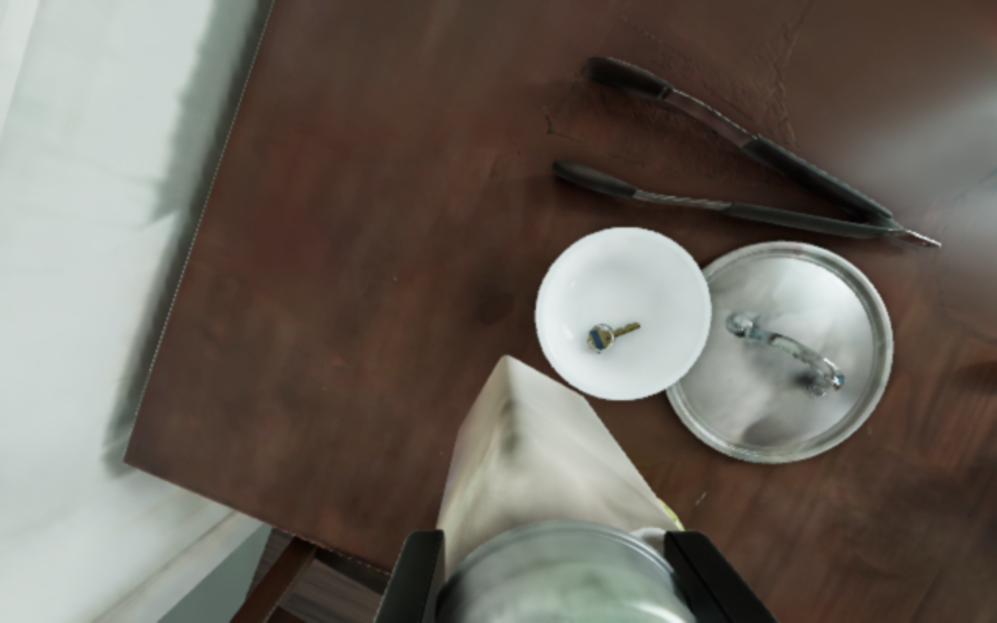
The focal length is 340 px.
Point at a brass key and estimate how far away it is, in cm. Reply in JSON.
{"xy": [605, 341], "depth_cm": 30.1}
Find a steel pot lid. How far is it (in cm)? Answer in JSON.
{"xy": [810, 387], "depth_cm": 29.0}
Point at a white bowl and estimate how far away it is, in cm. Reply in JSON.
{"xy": [670, 320], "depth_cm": 29.3}
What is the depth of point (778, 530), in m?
0.314
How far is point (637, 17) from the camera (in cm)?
28.9
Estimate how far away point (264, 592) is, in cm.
32.1
